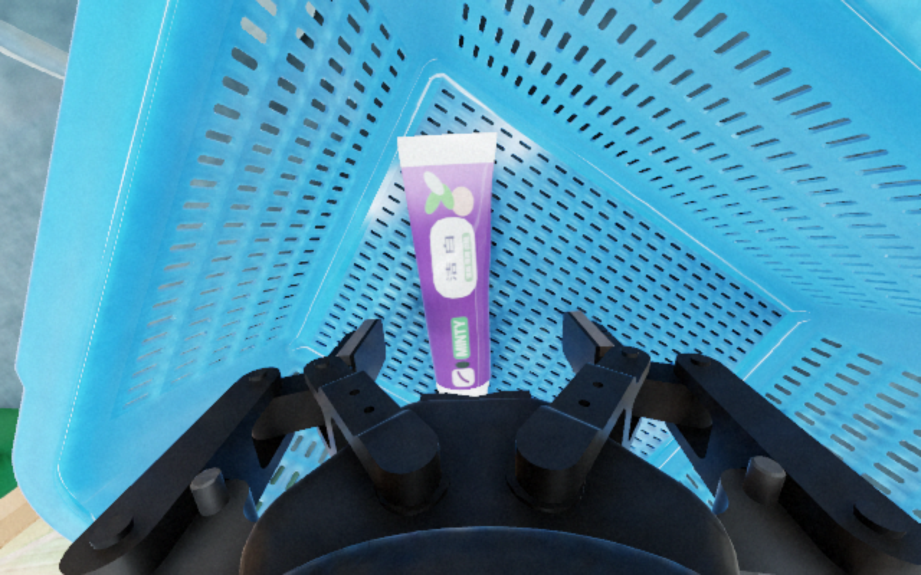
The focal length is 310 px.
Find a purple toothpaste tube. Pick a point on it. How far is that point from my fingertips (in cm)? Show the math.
Where the fingertips would meet: at (472, 329), depth ≈ 15.3 cm
Purple toothpaste tube: at (458, 329), depth ≈ 17.0 cm
Forward = object depth - fingertip depth = 17.0 - 15.3 = 1.7 cm
Right of the fingertips ≈ -0.7 cm
Down from the fingertips ≈ 0.3 cm
Distance = √(forward² + right² + down²) = √(1.7² + (-0.7)² + 0.3²) = 1.9 cm
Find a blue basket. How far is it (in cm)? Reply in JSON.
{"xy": [163, 109], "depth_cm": 7.3}
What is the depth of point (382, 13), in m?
0.117
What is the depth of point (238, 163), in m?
0.100
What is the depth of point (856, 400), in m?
0.167
